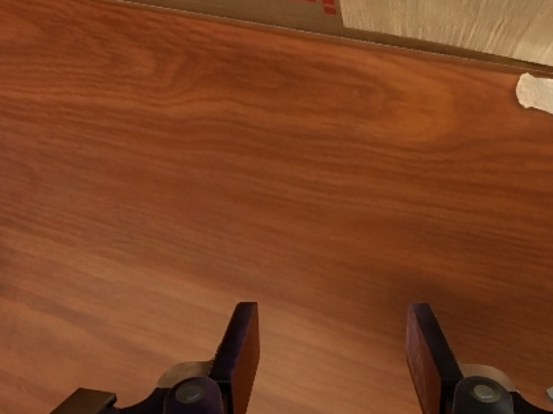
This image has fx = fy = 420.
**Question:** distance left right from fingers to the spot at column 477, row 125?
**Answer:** Right: 3.1 inches

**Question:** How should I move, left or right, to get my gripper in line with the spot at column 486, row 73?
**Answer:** Right

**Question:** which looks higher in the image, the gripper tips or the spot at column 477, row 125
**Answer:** The spot at column 477, row 125

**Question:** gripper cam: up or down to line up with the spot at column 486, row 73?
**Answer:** Up

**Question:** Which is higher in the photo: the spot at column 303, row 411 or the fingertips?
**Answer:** The fingertips

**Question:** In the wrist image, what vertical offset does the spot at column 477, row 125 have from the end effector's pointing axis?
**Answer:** Up: 2.2 inches

